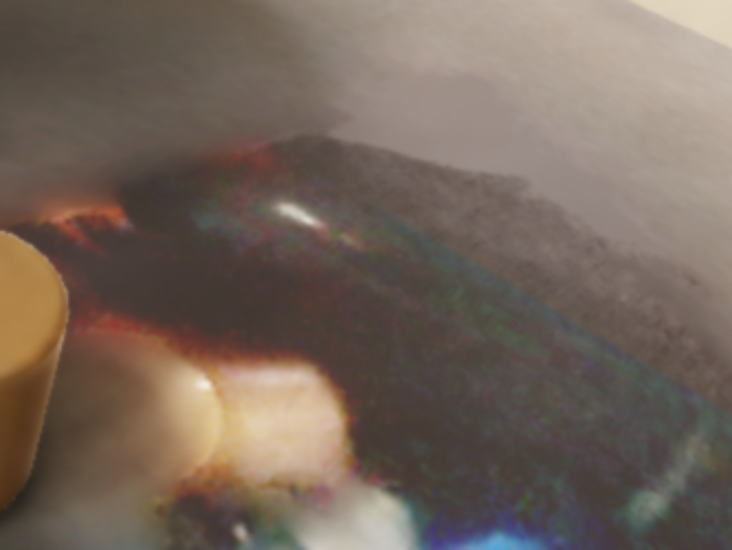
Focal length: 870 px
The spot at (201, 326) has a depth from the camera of 50 cm.
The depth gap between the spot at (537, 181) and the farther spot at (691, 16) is 49 cm.
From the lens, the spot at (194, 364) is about 48 cm away.
